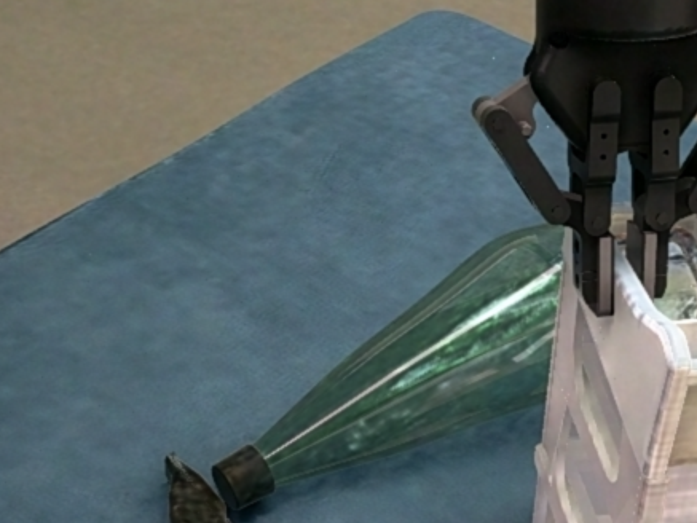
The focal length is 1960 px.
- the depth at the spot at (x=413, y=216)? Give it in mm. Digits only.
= 1281
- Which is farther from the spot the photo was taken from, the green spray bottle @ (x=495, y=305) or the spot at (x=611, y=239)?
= green spray bottle @ (x=495, y=305)
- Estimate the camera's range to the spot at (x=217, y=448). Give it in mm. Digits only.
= 1102
